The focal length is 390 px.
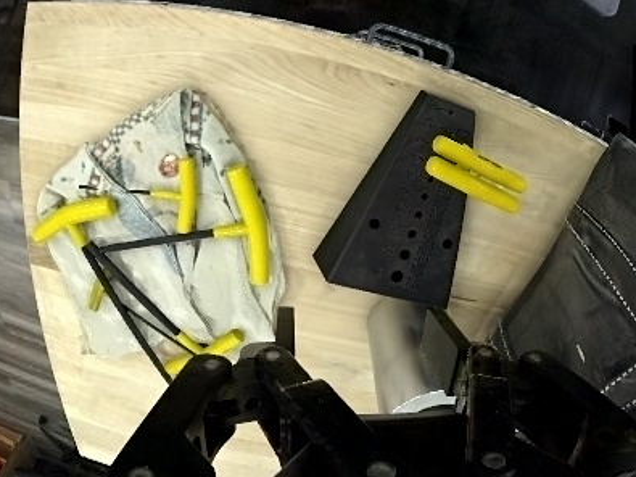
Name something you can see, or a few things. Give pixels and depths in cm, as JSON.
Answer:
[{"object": "large yellow hex key", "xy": [92, 211], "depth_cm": 35.4}, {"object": "small yellow hex key", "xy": [184, 165], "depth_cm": 34.2}, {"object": "off-white patterned cloth", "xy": [184, 277], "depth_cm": 39.7}]

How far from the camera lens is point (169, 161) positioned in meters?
0.351

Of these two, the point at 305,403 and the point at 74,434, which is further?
the point at 74,434

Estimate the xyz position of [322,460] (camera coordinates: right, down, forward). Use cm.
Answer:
(0.1, 4.9, 7.8)

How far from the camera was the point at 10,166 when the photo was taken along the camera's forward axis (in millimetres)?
1227

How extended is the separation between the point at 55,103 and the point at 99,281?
210 millimetres

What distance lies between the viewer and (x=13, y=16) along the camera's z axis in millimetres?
963

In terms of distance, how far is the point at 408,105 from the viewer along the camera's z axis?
0.339m

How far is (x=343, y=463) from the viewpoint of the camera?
0.070 m

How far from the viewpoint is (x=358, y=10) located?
1041 mm

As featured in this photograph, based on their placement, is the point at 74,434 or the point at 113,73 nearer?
the point at 113,73

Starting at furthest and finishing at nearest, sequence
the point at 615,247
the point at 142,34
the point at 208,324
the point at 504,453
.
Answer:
the point at 208,324 > the point at 142,34 > the point at 615,247 > the point at 504,453

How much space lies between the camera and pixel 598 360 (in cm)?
23.6

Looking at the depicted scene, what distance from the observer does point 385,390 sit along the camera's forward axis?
13.05 inches

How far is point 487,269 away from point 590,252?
144 mm

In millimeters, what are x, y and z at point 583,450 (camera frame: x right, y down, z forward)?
(71, 55, 77)

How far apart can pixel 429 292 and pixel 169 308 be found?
0.286 metres

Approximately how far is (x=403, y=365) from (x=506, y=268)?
18.3cm
